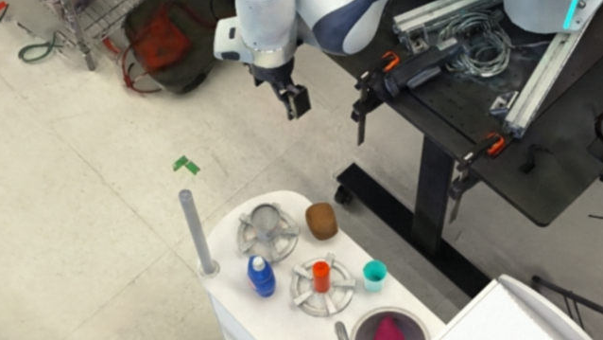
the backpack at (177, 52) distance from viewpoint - 2.75 metres.
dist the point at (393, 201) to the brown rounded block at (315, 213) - 0.53 metres.
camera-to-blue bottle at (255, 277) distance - 1.96 metres.
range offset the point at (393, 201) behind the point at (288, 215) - 0.42 metres.
